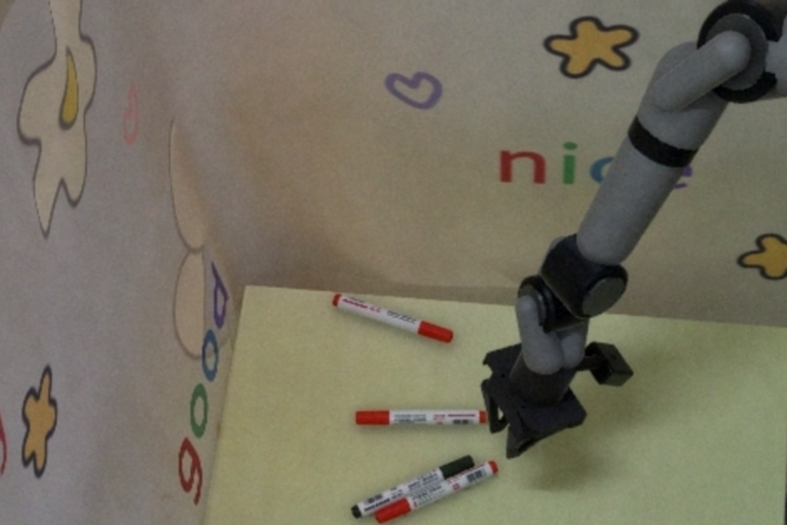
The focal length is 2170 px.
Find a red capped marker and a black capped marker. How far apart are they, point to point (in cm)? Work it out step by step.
Red capped marker: pixel (401, 417), depth: about 231.3 cm
Black capped marker: pixel (395, 495), depth: about 227.0 cm
Difference across the image: about 8.3 cm
Depth difference = 231.3 - 227.0 = 4.3 cm
Straight-line distance = sqrt(difference across the image^2 + depth difference^2) = sqrt(8.3^2 + 4.3^2) = 9.3 cm
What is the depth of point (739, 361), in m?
2.325
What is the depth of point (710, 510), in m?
2.245
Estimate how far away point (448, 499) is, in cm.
227.9
